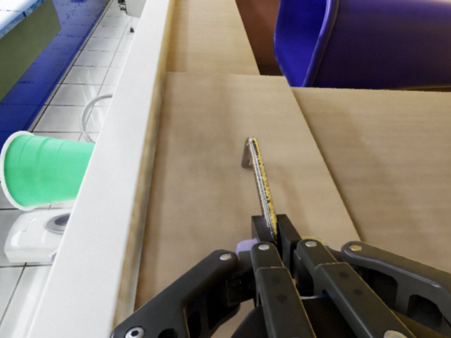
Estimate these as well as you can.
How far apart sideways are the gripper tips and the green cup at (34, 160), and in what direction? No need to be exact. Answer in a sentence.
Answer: I'd say 0.22 m to the left.
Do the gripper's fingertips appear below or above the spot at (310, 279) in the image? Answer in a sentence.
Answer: In the image, the gripper's fingertips are above the spot at (310, 279).
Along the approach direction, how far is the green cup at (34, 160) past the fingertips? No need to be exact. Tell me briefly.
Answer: 0.14 m.
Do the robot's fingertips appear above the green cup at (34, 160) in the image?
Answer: No.
